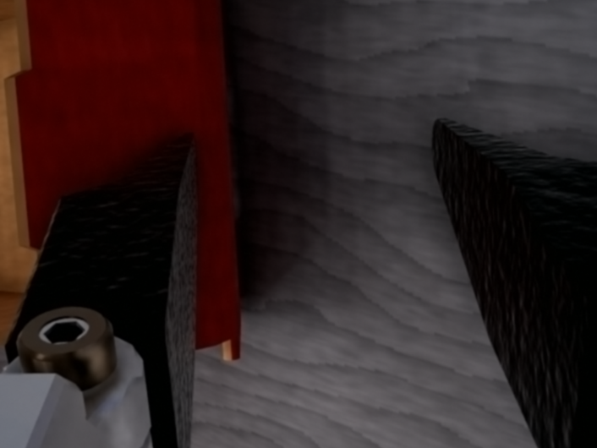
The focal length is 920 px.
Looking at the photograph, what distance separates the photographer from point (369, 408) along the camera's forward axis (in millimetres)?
157

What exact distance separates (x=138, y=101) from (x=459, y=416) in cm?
7.2

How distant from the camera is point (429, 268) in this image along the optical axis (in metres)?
0.15

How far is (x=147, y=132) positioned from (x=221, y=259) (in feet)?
0.07

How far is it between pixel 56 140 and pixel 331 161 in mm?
57

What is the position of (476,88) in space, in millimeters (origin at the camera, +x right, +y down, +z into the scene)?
(27, -20, 140)

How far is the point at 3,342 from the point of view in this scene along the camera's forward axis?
0.519 ft

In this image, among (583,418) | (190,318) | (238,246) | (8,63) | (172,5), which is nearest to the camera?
(583,418)

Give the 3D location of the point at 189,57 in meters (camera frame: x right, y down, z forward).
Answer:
(-0.015, -0.023, 0.127)

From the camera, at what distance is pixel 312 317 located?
0.529 ft

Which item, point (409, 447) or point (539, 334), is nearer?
point (539, 334)

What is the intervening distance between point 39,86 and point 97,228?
0.105ft

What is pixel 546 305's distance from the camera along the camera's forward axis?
82 mm

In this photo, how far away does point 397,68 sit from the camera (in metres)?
0.15

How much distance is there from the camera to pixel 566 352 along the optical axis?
0.08 m

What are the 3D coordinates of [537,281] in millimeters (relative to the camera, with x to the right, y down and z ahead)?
(22, 5, 84)

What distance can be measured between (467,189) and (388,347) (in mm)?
51

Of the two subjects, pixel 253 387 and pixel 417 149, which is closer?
pixel 417 149

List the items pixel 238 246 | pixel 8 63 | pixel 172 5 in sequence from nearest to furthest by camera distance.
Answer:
pixel 172 5 → pixel 238 246 → pixel 8 63

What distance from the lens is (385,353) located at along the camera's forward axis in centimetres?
15.4

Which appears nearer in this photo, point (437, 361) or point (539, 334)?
point (539, 334)

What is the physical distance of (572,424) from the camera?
77 millimetres

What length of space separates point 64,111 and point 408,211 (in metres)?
0.06
